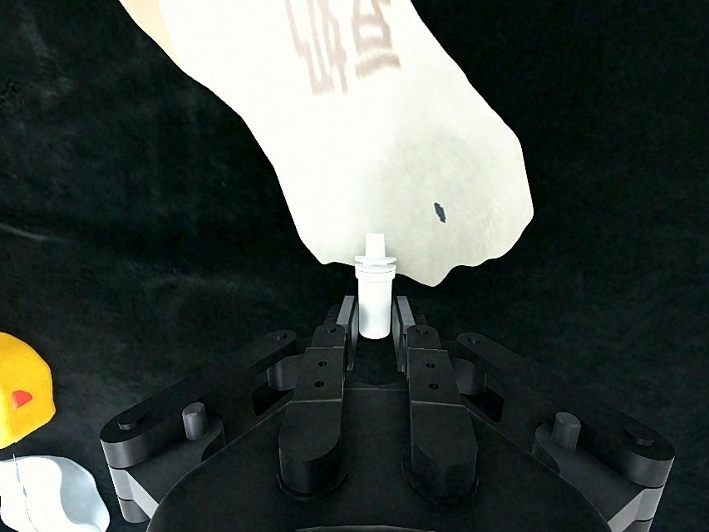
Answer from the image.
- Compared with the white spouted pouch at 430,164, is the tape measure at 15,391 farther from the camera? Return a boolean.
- True
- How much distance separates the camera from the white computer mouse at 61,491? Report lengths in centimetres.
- The camera is 23.9 cm from the white computer mouse at 61,491.
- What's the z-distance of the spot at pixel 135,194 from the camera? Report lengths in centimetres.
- The spot at pixel 135,194 sits about 19.3 cm away.
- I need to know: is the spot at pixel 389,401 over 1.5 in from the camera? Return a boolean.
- True
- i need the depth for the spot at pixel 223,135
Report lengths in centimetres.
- About 17.9 cm from the camera.
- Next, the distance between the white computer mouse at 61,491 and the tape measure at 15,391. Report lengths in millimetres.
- Around 95 mm, point to point.
